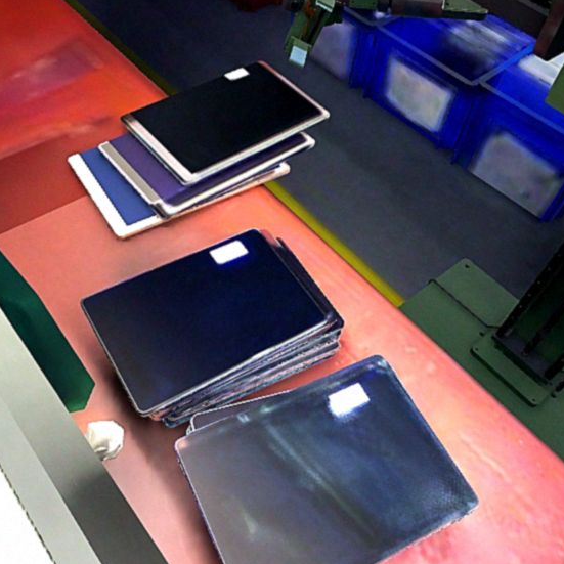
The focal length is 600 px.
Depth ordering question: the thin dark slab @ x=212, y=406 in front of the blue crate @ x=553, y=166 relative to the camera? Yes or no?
yes
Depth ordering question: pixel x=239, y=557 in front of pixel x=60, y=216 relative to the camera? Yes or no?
yes
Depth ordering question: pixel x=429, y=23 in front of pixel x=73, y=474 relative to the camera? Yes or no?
no
